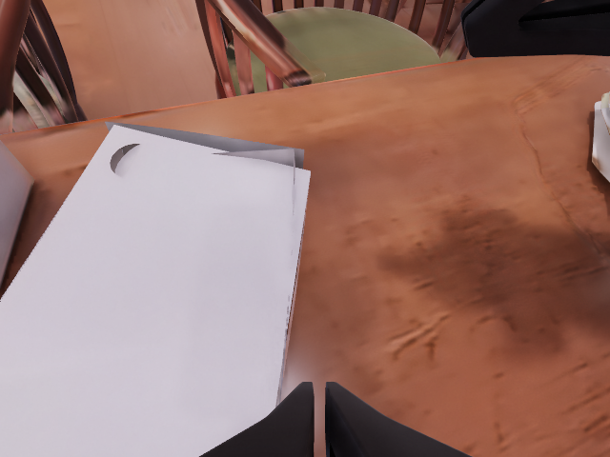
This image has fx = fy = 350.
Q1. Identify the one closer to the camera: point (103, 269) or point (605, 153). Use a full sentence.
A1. Of point (605, 153) and point (103, 269), the one nearer the lens is point (103, 269).

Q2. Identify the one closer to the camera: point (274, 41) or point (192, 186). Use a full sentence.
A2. Of point (192, 186) and point (274, 41), the one nearer the lens is point (192, 186).

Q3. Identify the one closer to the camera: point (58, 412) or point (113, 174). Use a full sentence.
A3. Of point (113, 174) and point (58, 412), the one nearer the lens is point (58, 412).

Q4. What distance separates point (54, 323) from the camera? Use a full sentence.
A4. Point (54, 323) is at a depth of 140 millimeters.

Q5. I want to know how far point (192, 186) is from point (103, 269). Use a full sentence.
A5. A string stretched from point (192, 186) to point (103, 269) would measure 60 millimeters.

